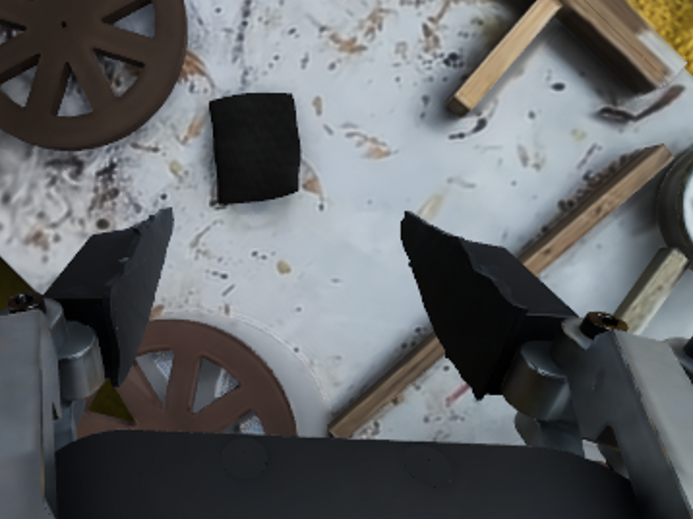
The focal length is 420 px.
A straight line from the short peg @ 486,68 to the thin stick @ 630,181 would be 0.092 m long.
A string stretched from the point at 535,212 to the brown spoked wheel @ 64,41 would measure 0.267 m.
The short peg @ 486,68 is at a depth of 0.241 m.
